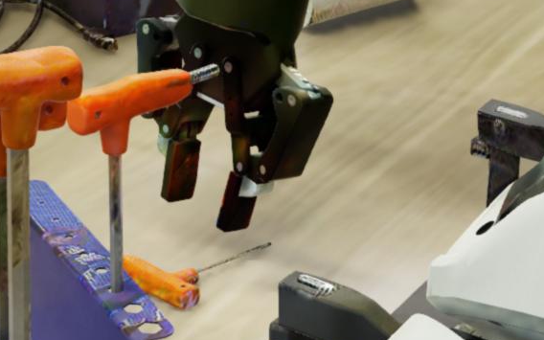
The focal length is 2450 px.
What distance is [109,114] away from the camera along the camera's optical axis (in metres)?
1.232

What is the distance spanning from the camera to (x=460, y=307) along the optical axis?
0.961m

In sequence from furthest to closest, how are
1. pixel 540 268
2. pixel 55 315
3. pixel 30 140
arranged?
pixel 55 315
pixel 30 140
pixel 540 268

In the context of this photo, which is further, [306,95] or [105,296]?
[306,95]

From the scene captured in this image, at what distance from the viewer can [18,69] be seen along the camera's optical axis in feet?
3.753

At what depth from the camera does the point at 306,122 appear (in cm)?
137.3

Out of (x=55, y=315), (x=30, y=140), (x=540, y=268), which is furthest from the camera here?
(x=55, y=315)

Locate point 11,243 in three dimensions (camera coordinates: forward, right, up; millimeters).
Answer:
(1188, -126, -36)

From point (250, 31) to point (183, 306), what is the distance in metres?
0.173

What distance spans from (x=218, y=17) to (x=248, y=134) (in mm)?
73

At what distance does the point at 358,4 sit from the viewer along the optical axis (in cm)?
180.3

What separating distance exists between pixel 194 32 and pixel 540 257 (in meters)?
0.520

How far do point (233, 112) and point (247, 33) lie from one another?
4.6cm

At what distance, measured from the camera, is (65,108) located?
3.895 feet

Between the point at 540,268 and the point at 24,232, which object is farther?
the point at 24,232

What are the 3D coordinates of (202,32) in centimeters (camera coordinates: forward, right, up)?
(141.1, -4.0, 7.9)

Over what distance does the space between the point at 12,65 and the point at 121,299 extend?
0.593 feet

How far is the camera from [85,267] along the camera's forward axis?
130.6cm

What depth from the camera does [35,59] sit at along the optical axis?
1.150 meters

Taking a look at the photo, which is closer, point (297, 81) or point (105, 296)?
point (105, 296)

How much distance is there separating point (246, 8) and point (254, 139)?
8.6 centimetres

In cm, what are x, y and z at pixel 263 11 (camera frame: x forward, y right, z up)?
(136.7, -0.5, 8.9)

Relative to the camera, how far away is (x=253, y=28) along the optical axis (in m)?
1.369
